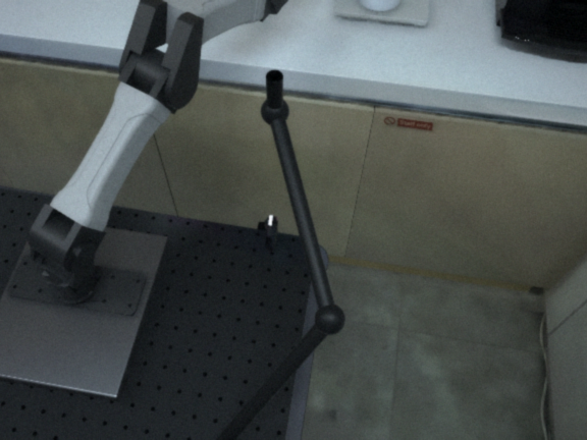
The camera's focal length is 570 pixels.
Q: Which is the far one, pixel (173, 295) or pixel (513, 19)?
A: pixel (513, 19)
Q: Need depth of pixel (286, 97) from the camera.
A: approx. 44.3 in
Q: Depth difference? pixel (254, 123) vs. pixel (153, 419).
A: approx. 16.0 in
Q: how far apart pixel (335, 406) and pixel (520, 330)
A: approx. 23.3 in
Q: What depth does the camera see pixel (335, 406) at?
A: approx. 61.6 in
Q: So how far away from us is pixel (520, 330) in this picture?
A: approx. 66.4 in
